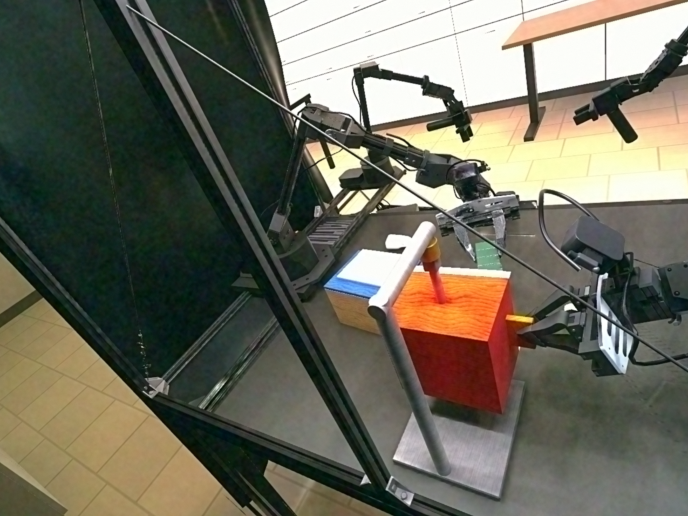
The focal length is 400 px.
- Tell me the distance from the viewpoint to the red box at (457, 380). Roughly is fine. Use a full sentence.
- The red box at (457, 380) lies at roughly 20 inches from the camera.
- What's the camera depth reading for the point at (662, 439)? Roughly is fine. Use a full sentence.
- Along the camera's viewing axis, the point at (662, 439) is 19 inches out.
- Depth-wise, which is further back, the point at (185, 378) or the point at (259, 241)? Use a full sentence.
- As for the point at (185, 378) and the point at (259, 241), the farther away is the point at (185, 378).
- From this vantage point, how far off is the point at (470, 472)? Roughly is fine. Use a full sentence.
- The point at (470, 472) lies at roughly 21 inches from the camera.
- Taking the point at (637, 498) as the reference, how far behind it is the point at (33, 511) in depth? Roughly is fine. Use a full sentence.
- From the viewpoint, the point at (33, 511) is farther than the point at (637, 498) by approximately 42 inches.
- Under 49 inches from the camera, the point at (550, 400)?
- Yep
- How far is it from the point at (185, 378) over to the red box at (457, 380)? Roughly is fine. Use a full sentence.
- A string stretched from the point at (185, 378) to the red box at (457, 380) would measure 26 inches.
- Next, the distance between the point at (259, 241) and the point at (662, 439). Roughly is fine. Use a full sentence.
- The distance from the point at (259, 241) to the point at (662, 439) is 21 inches.
